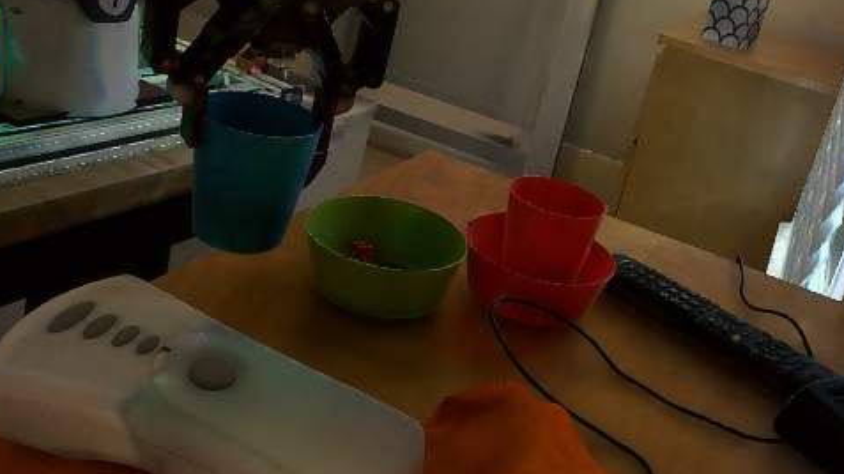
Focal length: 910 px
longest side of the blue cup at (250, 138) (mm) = 105
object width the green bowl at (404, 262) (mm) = 104
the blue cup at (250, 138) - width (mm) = 66
